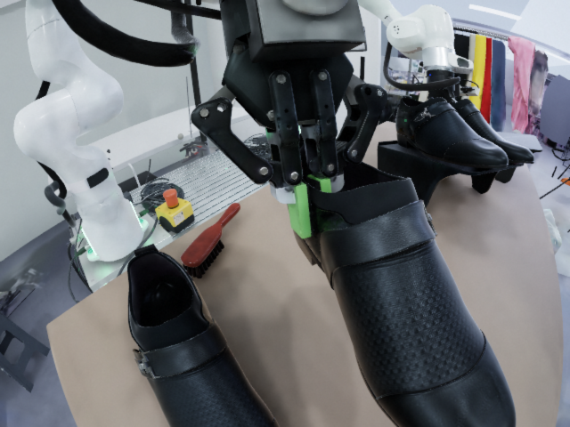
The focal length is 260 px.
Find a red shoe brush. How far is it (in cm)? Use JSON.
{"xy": [194, 261], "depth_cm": 32.0}
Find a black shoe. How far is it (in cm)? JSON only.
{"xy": [416, 128], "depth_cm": 40.4}
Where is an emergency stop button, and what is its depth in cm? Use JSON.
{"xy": [168, 215], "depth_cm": 59.8}
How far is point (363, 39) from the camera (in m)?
0.10
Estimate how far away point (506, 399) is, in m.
0.08
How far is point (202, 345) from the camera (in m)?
0.16
